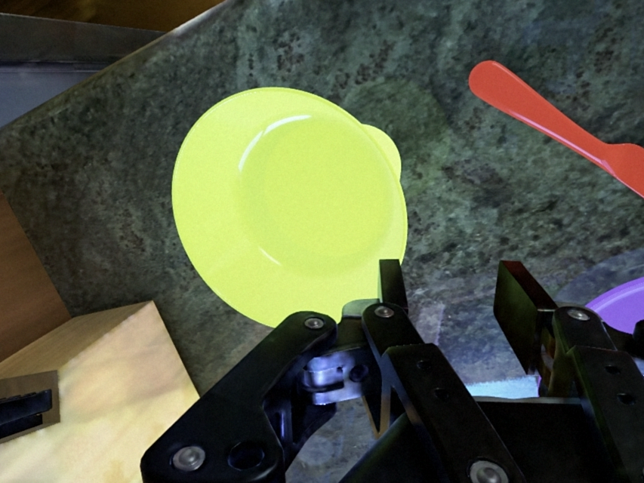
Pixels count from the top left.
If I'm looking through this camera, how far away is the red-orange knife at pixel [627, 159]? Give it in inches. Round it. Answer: 11 inches
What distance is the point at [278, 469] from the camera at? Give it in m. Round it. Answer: 0.08 metres
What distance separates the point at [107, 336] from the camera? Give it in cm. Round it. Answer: 39 centimetres
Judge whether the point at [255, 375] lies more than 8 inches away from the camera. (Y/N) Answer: N
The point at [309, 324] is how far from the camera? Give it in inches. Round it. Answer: 5 inches
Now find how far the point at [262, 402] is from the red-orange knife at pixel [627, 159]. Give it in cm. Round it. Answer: 29 centimetres
